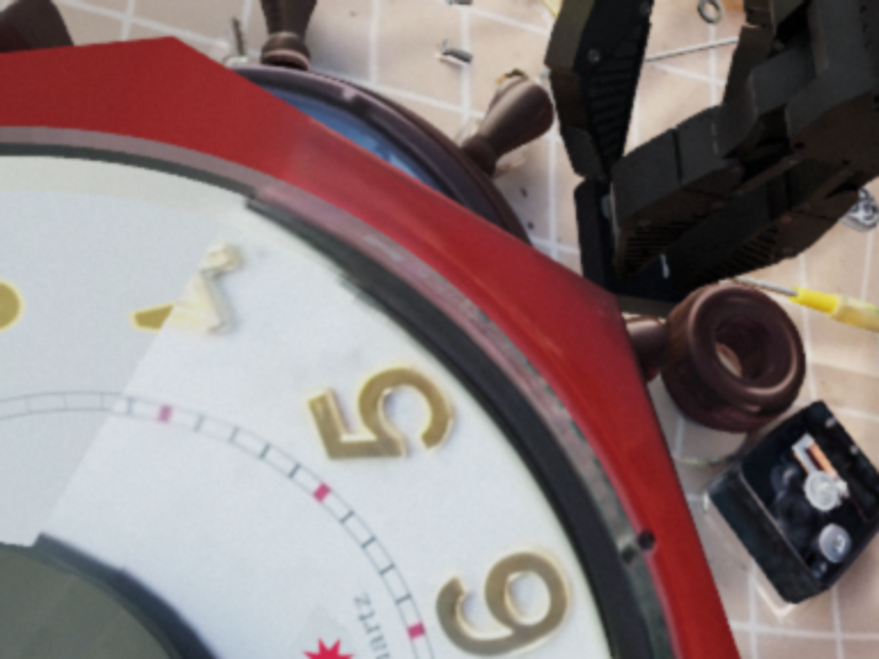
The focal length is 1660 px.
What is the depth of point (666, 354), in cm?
62.6
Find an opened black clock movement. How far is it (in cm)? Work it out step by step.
Location: (806, 476)
Endpoints: (757, 442), (851, 562)
Apparent size = √((851 − 757)² + (562 − 442)²) = 152 px
Real size ≈ 6.0 cm
Distance from the camera = focal length × real size / apparent size = 1660 × 6.0 / 152 = 65.5 cm
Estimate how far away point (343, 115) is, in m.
0.59
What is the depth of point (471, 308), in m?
0.54
